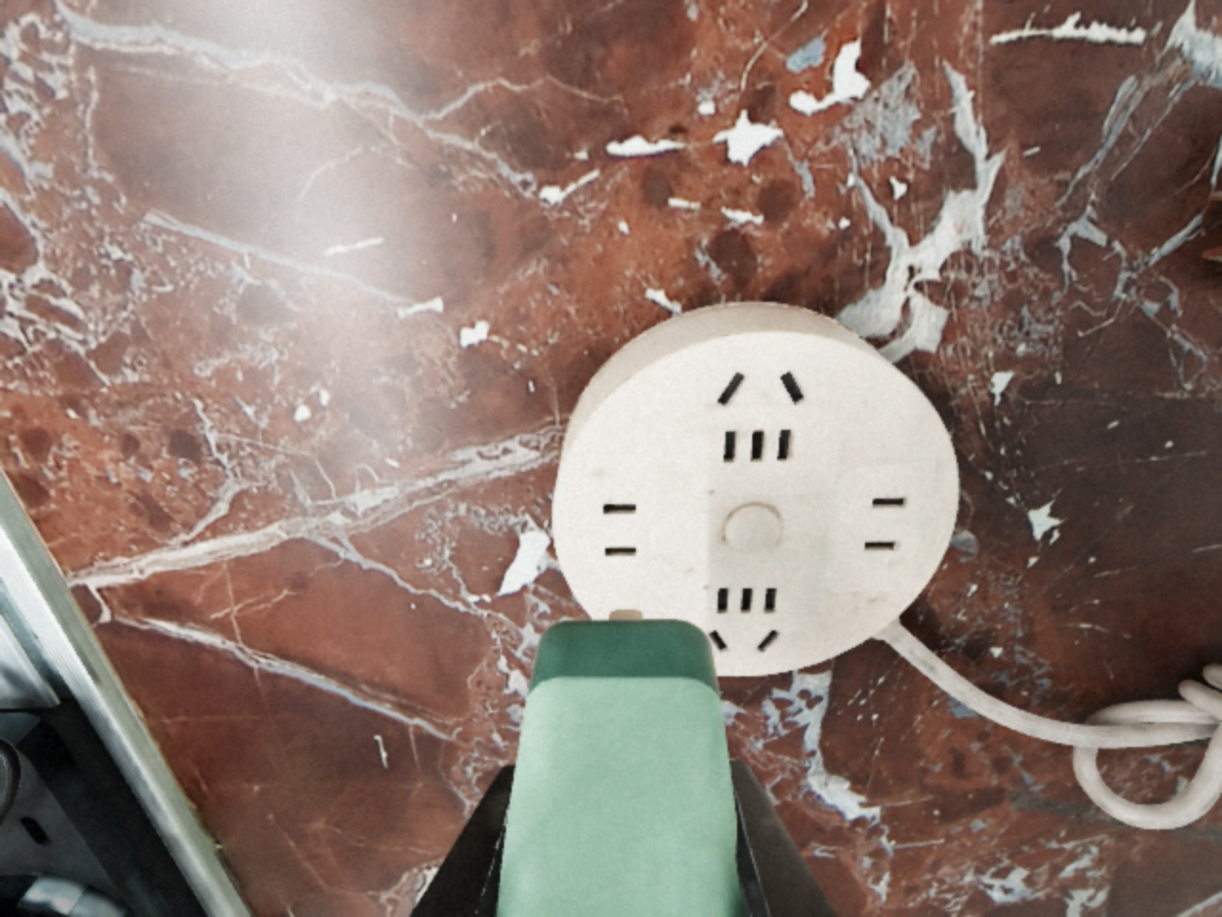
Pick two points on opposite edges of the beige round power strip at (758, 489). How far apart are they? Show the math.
Actual span ≈ 10.1 cm
Edges: (575, 405), (935, 571)
Span in pixels = √((935 - 575)² + (571 - 405)²) = 396 px
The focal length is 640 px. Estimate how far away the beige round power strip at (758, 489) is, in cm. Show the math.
Depth = focal length · actual span / span in pixels = 640 · 10.1 / 396 = 16.3 cm
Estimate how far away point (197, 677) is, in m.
0.225
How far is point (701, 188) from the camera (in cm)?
15.2
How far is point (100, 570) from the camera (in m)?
0.204
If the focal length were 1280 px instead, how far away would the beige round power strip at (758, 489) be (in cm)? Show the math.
Depth = focal length · actual span / span in pixels = 1280 · 10.1 / 396 = 32.6 cm
